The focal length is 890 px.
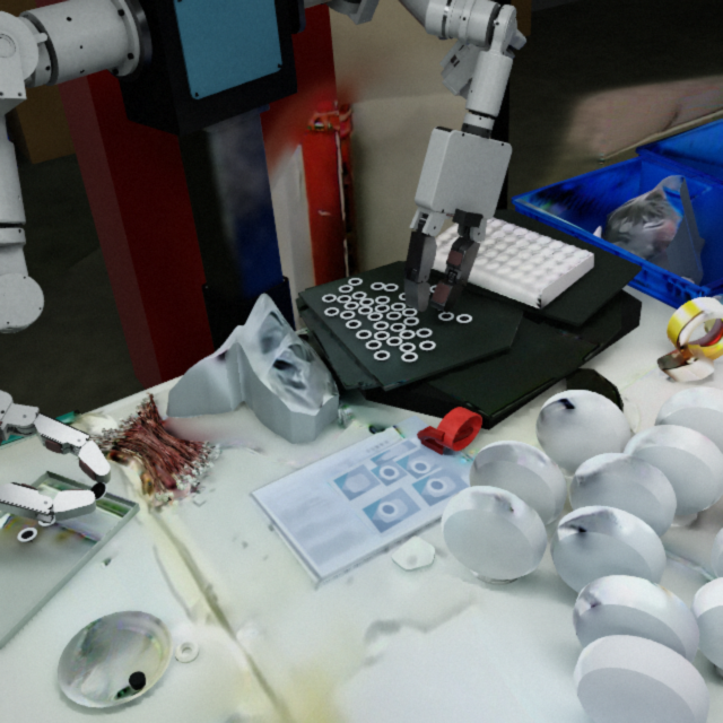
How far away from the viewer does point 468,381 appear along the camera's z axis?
142.6 centimetres

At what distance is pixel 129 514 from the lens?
4.186ft

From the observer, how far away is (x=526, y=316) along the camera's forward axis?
5.096 feet

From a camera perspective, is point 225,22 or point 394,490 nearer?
point 394,490

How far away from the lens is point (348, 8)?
6.056ft

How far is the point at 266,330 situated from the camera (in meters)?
1.444

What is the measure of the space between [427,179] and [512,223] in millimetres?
432

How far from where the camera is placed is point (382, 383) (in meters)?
1.404

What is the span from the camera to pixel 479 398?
1389mm

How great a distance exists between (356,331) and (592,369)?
0.403 metres

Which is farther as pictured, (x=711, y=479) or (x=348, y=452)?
(x=348, y=452)

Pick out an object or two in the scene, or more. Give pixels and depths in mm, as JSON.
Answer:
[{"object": "shallow round dish", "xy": [104, 658], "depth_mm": 1078}, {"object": "white disc", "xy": [491, 531], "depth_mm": 1063}, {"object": "printed instruction sheet", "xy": [357, 487], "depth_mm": 1298}, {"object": "white tray", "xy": [541, 258], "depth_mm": 1586}, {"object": "tape roll", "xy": [694, 354], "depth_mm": 1463}, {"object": "grey plastic bag", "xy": [258, 366], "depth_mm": 1416}]

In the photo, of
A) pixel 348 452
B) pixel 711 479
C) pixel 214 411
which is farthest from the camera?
pixel 214 411

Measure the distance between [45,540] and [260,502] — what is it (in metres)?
0.306

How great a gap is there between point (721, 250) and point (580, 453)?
980 millimetres

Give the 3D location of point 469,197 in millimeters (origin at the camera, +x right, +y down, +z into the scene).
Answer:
(172, -262, 1412)

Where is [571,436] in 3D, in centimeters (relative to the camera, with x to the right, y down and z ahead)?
(29.1, 10.4, 123.0)

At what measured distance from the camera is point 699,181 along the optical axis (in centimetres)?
197.8
